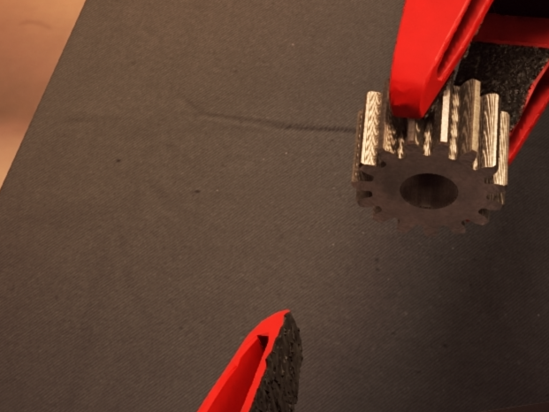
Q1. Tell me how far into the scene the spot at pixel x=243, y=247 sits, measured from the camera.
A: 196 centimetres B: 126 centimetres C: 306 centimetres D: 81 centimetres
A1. D

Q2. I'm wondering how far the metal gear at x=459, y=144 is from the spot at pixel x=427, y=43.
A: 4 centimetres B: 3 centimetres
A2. B

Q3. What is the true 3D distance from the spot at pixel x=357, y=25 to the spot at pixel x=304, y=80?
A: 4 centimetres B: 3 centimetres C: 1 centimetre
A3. A

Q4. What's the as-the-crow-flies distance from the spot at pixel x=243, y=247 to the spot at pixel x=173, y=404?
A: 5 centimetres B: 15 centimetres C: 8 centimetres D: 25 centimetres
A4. C

